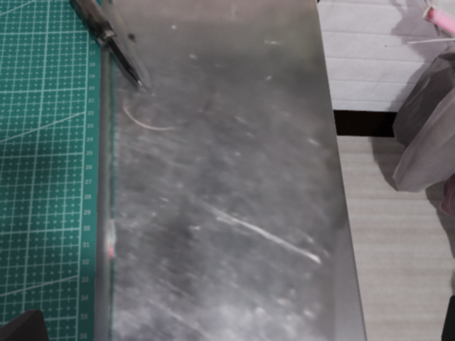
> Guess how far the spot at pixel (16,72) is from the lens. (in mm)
The depth of the spot at pixel (16,72) is 350 mm.
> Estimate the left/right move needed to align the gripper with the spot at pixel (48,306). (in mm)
Measured left/right from the fingertips, the spot at pixel (48,306) sits 105 mm to the left.
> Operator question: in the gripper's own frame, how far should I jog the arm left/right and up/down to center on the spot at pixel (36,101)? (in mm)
To center the spot at pixel (36,101) on the tool axis, the gripper moves 136 mm to the left and 29 mm down.
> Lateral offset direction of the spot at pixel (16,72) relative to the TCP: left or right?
To grasp the spot at pixel (16,72), the jaws have to slide left.
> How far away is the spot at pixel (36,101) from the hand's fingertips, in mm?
The distance separating the spot at pixel (36,101) from the fingertips is 278 mm.
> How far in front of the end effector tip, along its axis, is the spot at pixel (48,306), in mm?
The along-axis distance from the fingertips to the spot at pixel (48,306) works out to 131 mm.
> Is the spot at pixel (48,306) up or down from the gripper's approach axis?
For pointing at the spot at pixel (48,306), the required vertical shift in the gripper frame is down.
